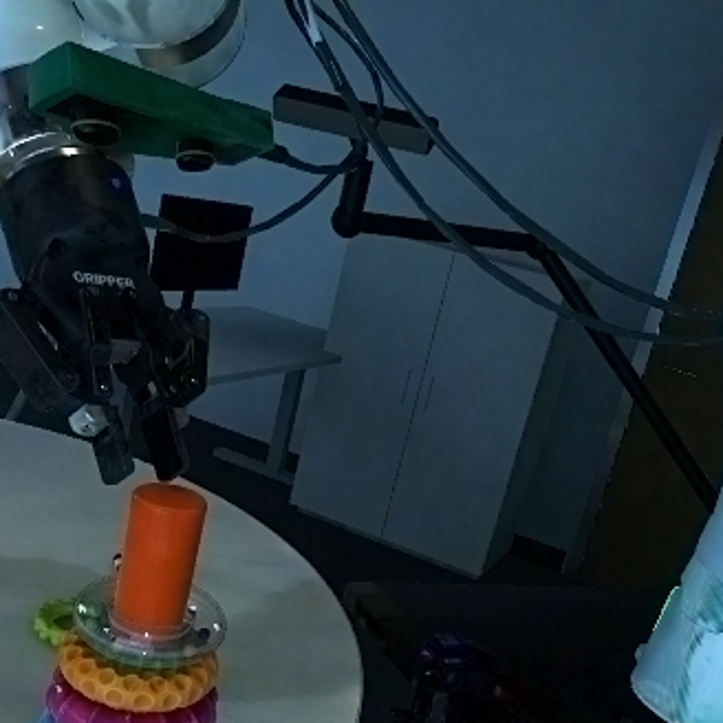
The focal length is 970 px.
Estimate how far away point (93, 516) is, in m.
0.958
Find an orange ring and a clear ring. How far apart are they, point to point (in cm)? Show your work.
Orange ring: pixel (104, 682), depth ≈ 50.7 cm
Clear ring: pixel (148, 651), depth ≈ 49.7 cm
Offset in the image plane ≈ 3.1 cm
Depth offset = 50.7 − 49.7 = 1.0 cm
Distance = √(offset in the image plane² + depth offset²) = √(3.1² + 1.0²) = 3.3 cm
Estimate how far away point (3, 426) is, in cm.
115.1
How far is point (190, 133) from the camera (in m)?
0.508
